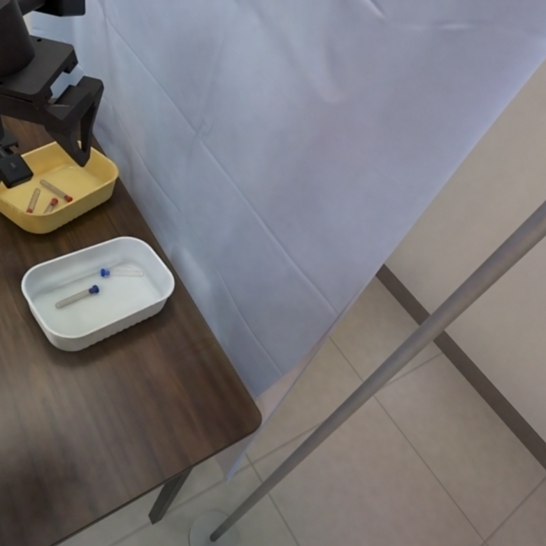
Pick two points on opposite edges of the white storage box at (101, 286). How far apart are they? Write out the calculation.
True span ≈ 24.8 cm
Edge pixels: (35, 318), (160, 259)
Span in the image = √((160 − 35)² + (318 − 259)²) = 138 px
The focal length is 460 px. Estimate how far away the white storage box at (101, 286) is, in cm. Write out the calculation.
Depth = focal length × true span ÷ span in the image = 460 × 24.8 ÷ 138 = 82.7 cm
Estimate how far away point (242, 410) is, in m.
0.799
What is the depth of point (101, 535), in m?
1.258
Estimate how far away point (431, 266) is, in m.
2.045
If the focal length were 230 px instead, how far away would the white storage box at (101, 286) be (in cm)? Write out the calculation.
Depth = focal length × true span ÷ span in the image = 230 × 24.8 ÷ 138 = 41.3 cm
